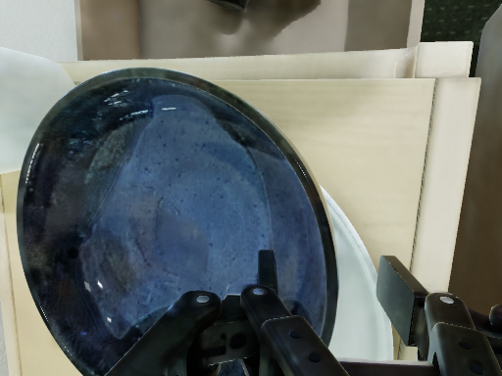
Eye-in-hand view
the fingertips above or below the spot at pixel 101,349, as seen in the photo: above
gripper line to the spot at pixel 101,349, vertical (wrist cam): down: 7 centimetres
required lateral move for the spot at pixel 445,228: right
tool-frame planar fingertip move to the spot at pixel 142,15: left: 18 centimetres, up: 19 centimetres
